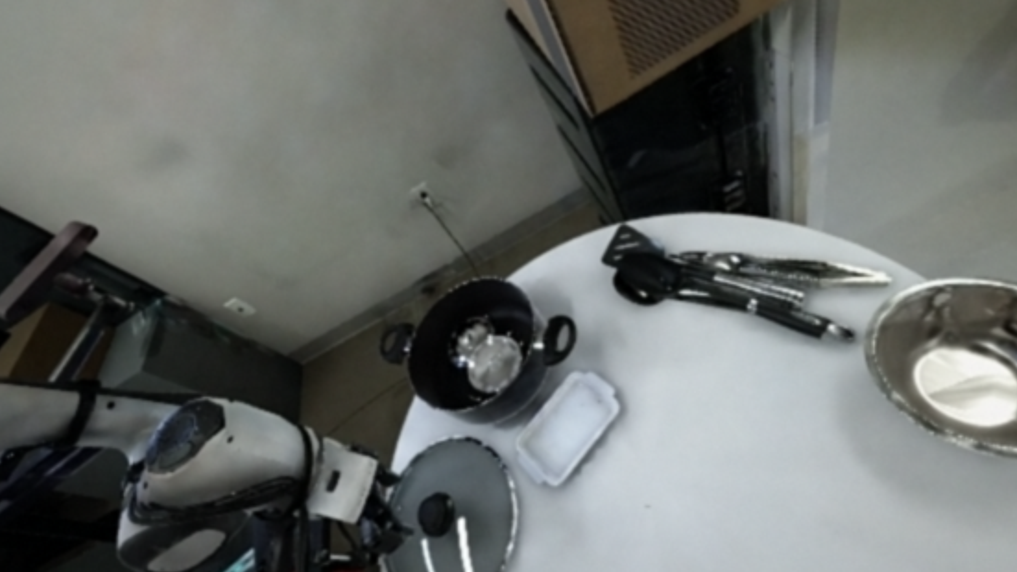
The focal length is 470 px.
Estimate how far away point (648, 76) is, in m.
0.78
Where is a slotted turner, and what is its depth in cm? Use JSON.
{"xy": [707, 275], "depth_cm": 74.0}
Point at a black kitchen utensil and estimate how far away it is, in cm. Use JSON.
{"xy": [639, 264], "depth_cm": 80.1}
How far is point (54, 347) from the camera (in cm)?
158.9
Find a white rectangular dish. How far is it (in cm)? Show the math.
Position in the image: (550, 456)
Opposite edges: (528, 474), (603, 380)
Span in pixels = sqrt((603 - 528)^2 + (474 - 380)^2) = 120 px
Physical span: about 18.1 cm
Depth = focal length * physical span / span in pixels = 470 * 18.1 / 120 = 70.9 cm
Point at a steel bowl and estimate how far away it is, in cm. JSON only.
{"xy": [969, 338], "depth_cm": 56.0}
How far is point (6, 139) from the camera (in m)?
1.30
